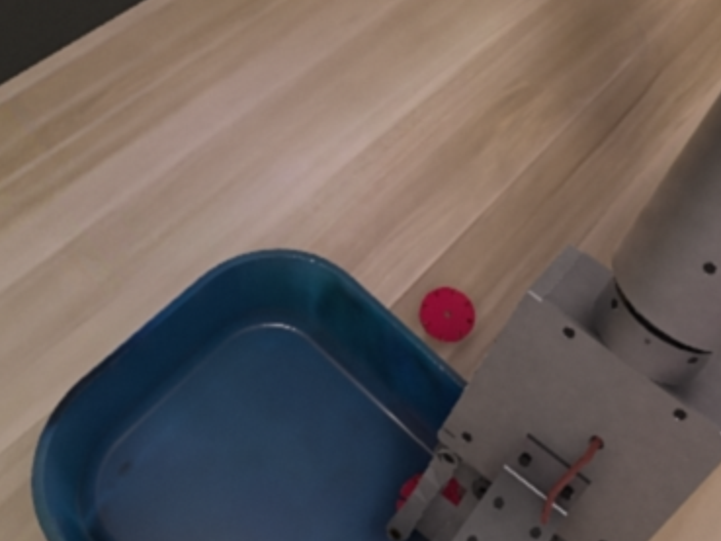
Query: Camera-to-red notched disc at (x=460, y=311) range? Answer in a sentence.
Result: It's about 497 millimetres away.
Query: Would you say pixel (x=212, y=176) lies more than 900 millimetres from where the camera is?
Result: no
Query: Estimate, in the real 3D scene, the distance from the red notched disc at (x=460, y=311) to pixel (x=614, y=223). Tell me briefly.
Result: Somewhere around 127 millimetres.
Query: Estimate how far pixel (x=212, y=176) lies from pixel (x=305, y=258) in the physical scene. Answer in a sentence.
Result: They're about 113 millimetres apart.
Query: Is pixel (x=305, y=258) further away from the camera than pixel (x=210, y=180)?
Result: no
Query: Pixel (x=235, y=84) and pixel (x=550, y=368): which of them is farther from the lens? Answer in a sentence.
Result: I'd go with pixel (x=235, y=84).
Query: Depth reading at pixel (x=170, y=18)? Tell me briefly.
Result: Looks like 544 millimetres.
Query: From this vantage point, how far off is pixel (x=614, y=223)? Tell me briefly.
Result: Depth: 542 millimetres.
